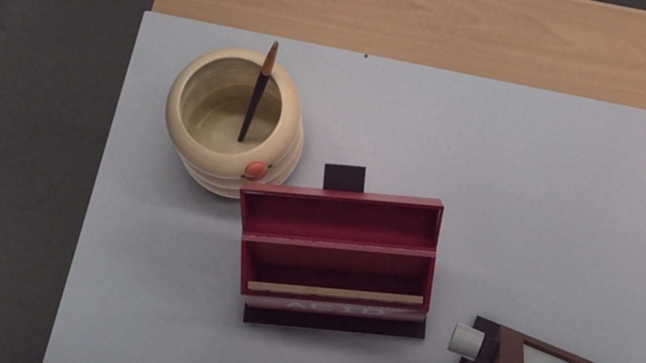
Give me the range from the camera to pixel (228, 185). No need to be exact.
33 inches
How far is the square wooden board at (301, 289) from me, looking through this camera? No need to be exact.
30 inches
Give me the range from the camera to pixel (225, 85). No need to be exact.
35 inches
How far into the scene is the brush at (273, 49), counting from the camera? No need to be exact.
31 inches
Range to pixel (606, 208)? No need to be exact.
35 inches
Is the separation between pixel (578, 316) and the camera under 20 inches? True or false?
false
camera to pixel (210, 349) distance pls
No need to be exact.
34 inches
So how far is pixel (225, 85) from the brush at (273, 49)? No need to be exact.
5 inches
